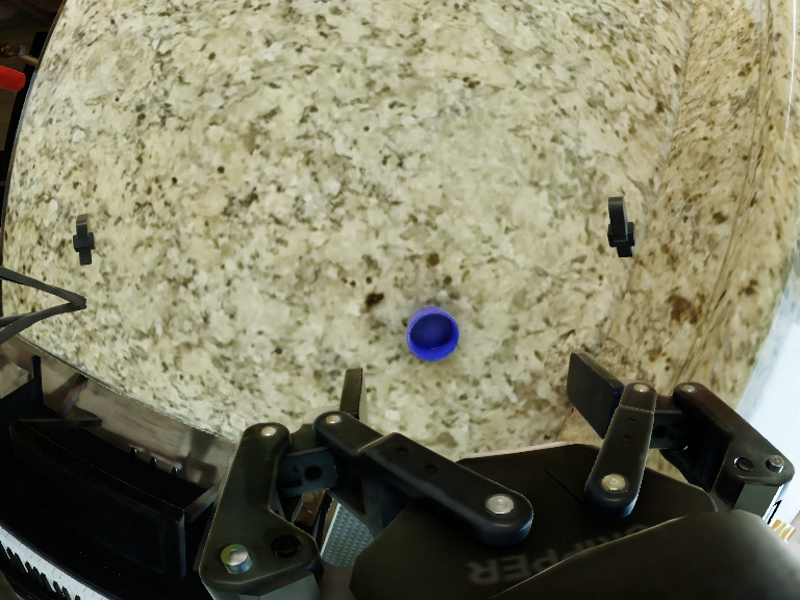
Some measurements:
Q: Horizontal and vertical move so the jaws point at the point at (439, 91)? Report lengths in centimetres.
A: Left: 0.4 cm, up: 13.5 cm
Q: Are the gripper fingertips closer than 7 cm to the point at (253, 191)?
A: No
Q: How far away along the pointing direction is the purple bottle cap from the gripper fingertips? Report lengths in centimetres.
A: 6.2 cm
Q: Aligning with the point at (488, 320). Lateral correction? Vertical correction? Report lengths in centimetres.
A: Right: 2.7 cm, up: 0.0 cm
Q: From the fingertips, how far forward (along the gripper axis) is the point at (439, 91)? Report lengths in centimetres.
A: 6.8 cm
